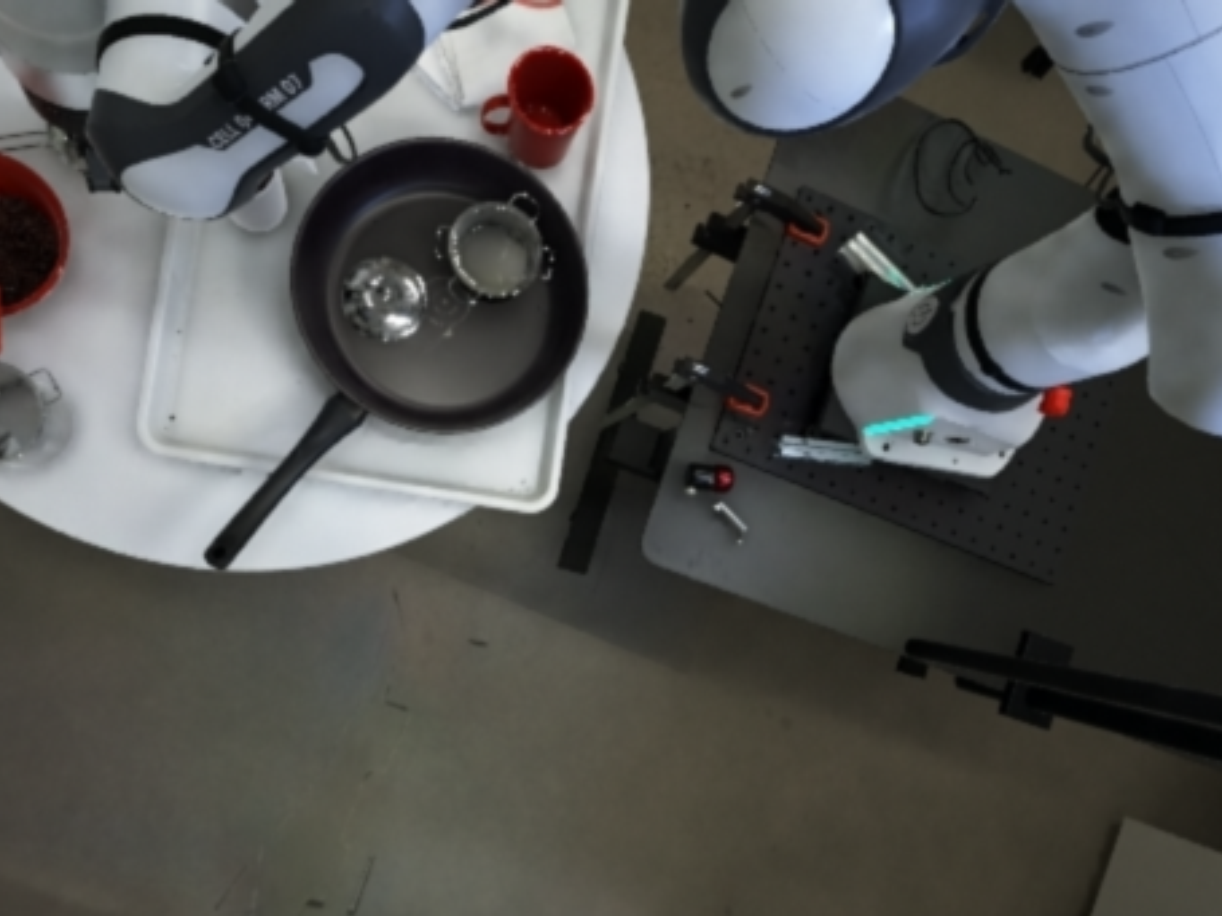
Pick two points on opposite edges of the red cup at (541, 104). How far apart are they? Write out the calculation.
Real span ≈ 8.7 cm
Edges: (508, 79), (577, 131)
Apparent span = √((577 - 508)² + (131 - 79)²) = 86 px
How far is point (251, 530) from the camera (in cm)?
63.9
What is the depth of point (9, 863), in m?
1.350
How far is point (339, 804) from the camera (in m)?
1.437
